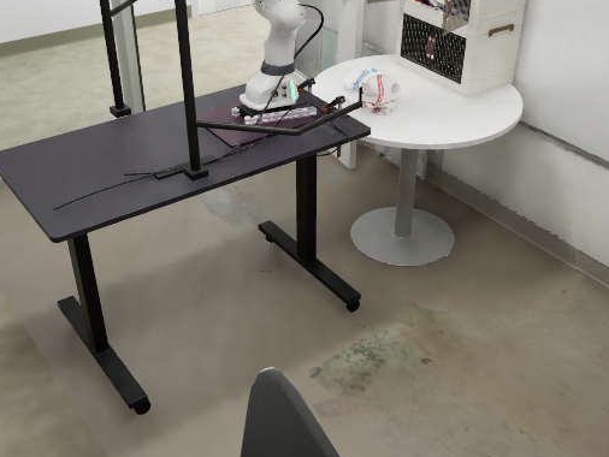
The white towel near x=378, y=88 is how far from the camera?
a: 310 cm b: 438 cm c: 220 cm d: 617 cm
a
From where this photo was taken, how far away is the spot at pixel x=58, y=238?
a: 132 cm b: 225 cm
b
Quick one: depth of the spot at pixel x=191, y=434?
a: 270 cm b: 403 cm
a
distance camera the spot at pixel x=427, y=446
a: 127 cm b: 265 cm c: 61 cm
b
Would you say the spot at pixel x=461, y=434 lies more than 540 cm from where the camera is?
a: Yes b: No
b
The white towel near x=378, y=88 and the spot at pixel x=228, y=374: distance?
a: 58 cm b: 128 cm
b
